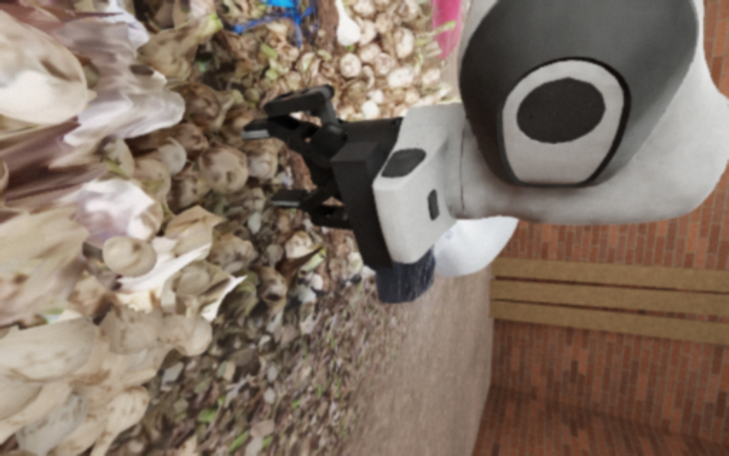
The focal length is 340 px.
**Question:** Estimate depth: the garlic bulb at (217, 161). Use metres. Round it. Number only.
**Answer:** 0.37

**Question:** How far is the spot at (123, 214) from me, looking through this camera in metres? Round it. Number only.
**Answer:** 0.17

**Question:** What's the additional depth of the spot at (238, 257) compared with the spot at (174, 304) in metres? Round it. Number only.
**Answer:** 0.10

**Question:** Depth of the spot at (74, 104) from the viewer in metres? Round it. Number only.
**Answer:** 0.14

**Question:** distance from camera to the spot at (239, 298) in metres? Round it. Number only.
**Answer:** 0.36

